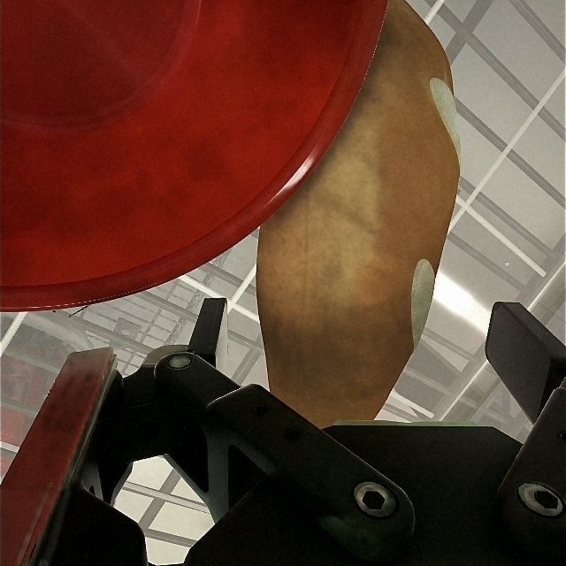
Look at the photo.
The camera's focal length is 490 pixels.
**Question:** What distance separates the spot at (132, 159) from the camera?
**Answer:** About 14.2 cm.

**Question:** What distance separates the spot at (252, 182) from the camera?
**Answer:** About 12.1 cm.

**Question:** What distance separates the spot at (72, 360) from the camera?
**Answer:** About 10.8 cm.

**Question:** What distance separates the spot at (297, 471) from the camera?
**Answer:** About 7.9 cm.

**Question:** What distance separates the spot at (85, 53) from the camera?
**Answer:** About 14.0 cm.

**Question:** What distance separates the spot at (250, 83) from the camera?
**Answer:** About 13.6 cm.

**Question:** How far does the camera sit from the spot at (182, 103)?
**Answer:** Estimated at 14.5 cm.

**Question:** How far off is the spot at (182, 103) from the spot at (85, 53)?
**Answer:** Somewhere around 3.0 cm.

